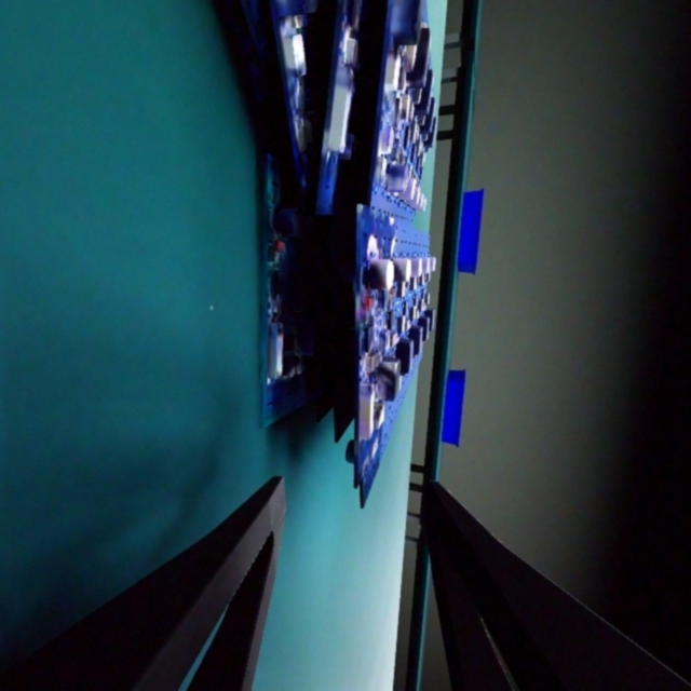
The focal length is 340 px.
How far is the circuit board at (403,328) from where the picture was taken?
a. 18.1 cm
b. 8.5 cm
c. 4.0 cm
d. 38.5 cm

a. 18.1 cm

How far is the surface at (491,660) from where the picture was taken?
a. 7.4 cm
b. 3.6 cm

a. 7.4 cm

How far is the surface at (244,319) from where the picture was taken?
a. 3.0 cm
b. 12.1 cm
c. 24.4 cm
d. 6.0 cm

b. 12.1 cm

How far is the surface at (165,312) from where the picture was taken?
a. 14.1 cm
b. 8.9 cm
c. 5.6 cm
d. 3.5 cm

b. 8.9 cm

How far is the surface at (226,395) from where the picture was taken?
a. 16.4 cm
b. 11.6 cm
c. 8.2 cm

b. 11.6 cm

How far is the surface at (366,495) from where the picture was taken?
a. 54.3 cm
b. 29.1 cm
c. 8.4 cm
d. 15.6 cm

d. 15.6 cm

